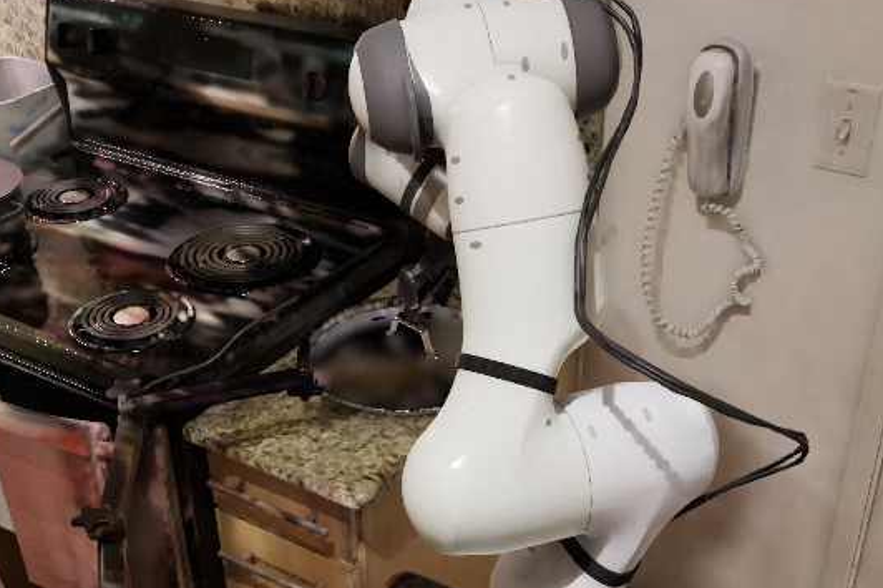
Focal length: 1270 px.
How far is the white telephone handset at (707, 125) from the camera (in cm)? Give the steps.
Physical size ≈ 19.2 cm
Edges: (702, 195), (714, 48)
Size in the image = √((714 − 702)² + (195 − 48)²) = 147 px
Distance = focal length × physical size / size in the image = 1270 × 19.2 / 147 = 165.9 cm
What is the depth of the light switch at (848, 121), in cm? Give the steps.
Physical size ≈ 11.3 cm
Edges: (840, 172), (855, 83)
Size in the image = √((855 − 840)² + (172 − 83)²) = 90 px
Distance = focal length × physical size / size in the image = 1270 × 11.3 / 90 = 159.5 cm
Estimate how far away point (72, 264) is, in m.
1.954
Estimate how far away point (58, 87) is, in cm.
227.7
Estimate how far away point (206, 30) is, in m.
2.014
